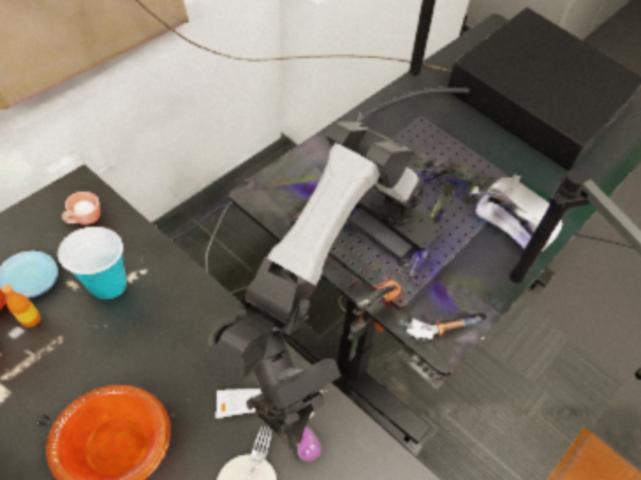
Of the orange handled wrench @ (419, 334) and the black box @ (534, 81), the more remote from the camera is the black box.
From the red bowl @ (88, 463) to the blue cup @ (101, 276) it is three hundred eleven millimetres.
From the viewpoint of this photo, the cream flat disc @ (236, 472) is nine hundred eighty-five millimetres away.
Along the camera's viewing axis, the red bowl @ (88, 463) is nine hundred ninety-one millimetres out.
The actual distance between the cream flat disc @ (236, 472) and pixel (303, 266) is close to four hundred twenty-four millimetres.
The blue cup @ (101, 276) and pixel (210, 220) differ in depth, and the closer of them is the blue cup @ (101, 276).
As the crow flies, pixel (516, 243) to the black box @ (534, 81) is four hundred forty-six millimetres.
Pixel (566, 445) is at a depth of one thousand seven hundred fifty-one millimetres.
